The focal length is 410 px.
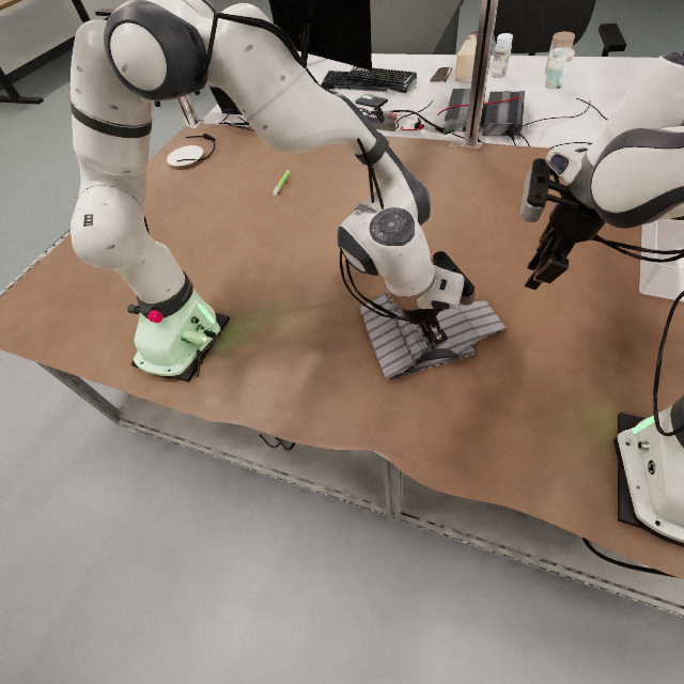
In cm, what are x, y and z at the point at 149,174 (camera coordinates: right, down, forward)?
(-72.5, -62.9, 153.9)

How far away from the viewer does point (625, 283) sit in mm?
975

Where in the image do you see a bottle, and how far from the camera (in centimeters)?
(496, 73), 166.6 centimeters

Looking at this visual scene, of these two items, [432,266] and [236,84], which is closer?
[236,84]

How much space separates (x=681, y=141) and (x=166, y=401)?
95.6 centimetres

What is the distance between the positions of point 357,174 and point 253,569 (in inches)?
53.76

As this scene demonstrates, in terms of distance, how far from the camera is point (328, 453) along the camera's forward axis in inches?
57.04

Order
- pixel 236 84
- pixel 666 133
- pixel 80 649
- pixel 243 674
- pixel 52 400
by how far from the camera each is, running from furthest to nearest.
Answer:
1. pixel 52 400
2. pixel 80 649
3. pixel 243 674
4. pixel 236 84
5. pixel 666 133

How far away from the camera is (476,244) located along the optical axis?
1114mm

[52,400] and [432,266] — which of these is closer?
[432,266]

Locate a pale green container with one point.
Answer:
(558, 72)

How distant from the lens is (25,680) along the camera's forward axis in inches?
49.49

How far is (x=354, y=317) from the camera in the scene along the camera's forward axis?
1.010 m

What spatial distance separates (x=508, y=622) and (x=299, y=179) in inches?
60.43

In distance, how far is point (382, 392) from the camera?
87.7 cm

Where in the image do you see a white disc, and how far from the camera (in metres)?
[175, 155], 1.584 metres

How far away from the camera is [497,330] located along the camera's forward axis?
3.036 feet

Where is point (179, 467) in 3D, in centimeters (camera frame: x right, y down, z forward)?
(-64.1, 49.4, 161.1)

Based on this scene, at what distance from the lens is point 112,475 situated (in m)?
1.625

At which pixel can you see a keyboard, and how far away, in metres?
(332, 77), 1.823 metres

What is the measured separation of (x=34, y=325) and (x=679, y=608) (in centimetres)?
190.1
